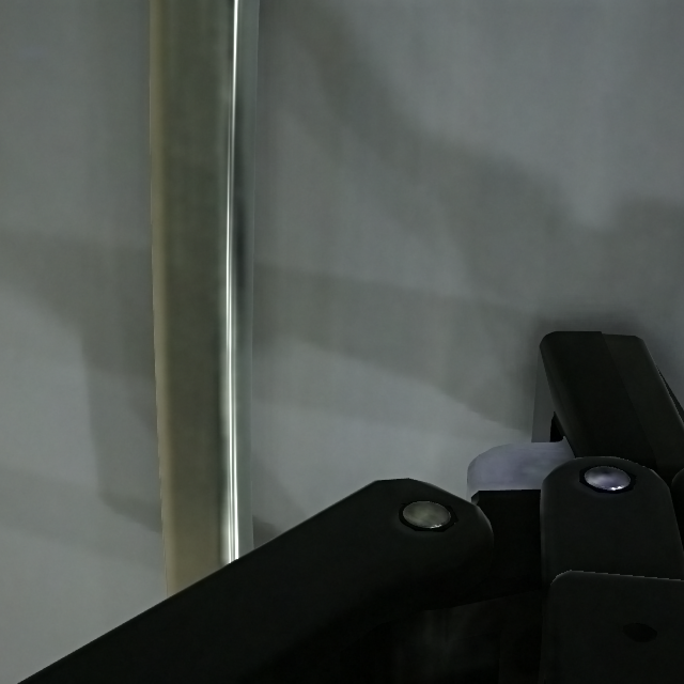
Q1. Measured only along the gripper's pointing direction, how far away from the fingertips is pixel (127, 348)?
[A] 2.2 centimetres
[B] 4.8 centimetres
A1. B

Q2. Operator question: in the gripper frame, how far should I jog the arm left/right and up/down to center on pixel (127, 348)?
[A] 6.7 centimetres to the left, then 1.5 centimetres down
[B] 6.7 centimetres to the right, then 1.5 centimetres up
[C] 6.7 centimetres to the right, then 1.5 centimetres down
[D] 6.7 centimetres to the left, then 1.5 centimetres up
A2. A

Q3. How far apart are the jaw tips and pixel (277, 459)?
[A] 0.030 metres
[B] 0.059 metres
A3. B

